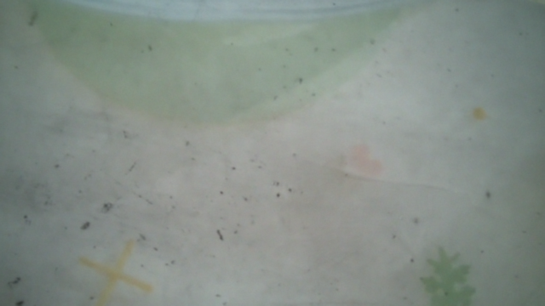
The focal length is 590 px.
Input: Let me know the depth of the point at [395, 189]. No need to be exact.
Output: Looks like 26 cm.
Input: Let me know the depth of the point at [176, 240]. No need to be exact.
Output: Looks like 25 cm.
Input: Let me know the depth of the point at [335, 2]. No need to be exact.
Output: Looks like 29 cm.
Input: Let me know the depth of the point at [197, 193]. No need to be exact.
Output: Looks like 26 cm.
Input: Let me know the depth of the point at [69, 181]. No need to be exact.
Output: Looks like 26 cm.
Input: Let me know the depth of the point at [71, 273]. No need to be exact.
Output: Looks like 25 cm.
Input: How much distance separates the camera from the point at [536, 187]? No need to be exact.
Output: I'd estimate 26 cm.
